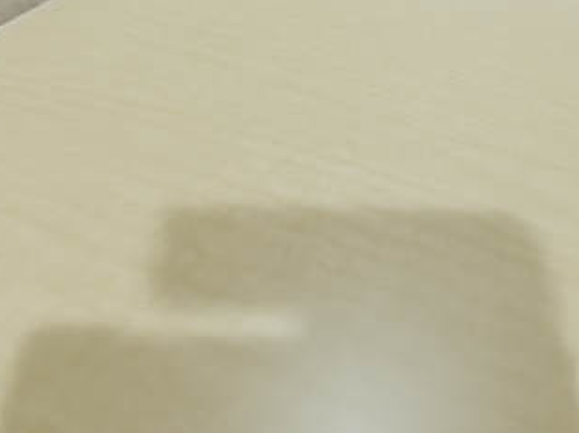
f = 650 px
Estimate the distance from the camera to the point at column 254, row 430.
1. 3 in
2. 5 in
2
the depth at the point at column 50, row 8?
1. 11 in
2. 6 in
1
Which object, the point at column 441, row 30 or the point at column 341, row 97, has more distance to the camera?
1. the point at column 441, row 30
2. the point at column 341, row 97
1
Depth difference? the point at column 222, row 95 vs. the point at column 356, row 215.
2 in.
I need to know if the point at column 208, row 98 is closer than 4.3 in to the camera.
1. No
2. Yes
1
